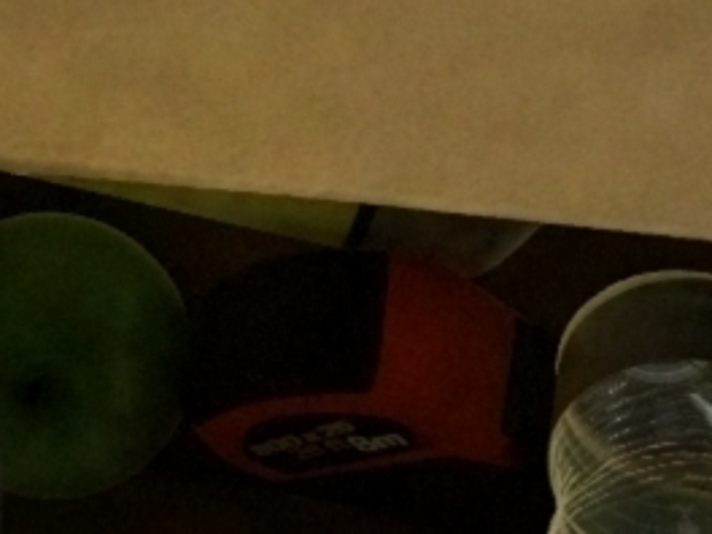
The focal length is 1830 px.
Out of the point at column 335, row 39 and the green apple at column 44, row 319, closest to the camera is the point at column 335, row 39.
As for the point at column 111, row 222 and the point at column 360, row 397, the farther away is the point at column 111, row 222.
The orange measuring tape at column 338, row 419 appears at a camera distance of 45 cm.
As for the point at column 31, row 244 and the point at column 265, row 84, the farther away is the point at column 31, row 244.
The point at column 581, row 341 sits 45 cm from the camera.
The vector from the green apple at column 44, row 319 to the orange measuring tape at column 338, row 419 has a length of 8 cm.
